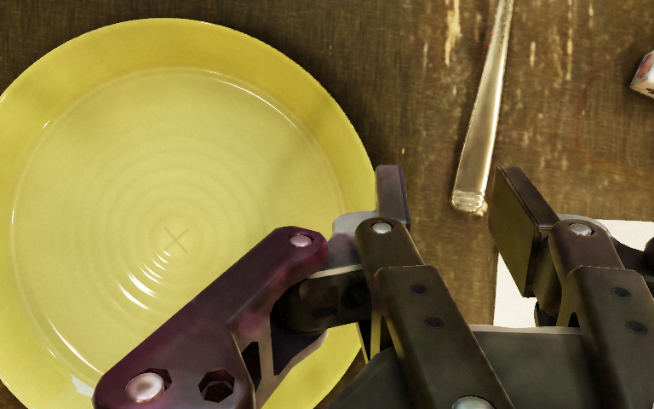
Along the gripper's pointing direction, the metal spoon located at 469,159 lies ahead of the fingertips by seven centimetres.
The lateral move that lines the hand up with the metal spoon located at 469,159 is two centimetres to the right.
Along where the gripper points, the separation between its tips and the spot at 157,35 is eight centimetres.
Along its own axes, the gripper should go toward the spot at 157,35 by eleven centimetres to the left and three centimetres up.
The jaws are nearer to one of the spot at 310,129 and the spot at 621,181, namely the spot at 310,129.
